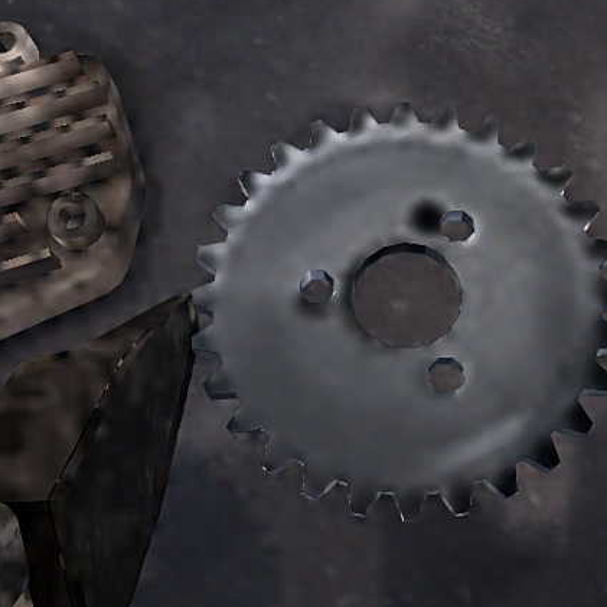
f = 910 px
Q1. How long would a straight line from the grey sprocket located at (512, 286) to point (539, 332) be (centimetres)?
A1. 0.8

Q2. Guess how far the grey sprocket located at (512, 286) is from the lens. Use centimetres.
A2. 12.8

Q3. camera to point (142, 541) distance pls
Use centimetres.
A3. 10.0

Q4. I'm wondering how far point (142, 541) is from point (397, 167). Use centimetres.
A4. 6.6

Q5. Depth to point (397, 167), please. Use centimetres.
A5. 13.6

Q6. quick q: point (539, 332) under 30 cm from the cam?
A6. yes

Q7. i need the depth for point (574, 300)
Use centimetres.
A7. 12.7

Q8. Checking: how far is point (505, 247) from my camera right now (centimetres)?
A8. 13.0

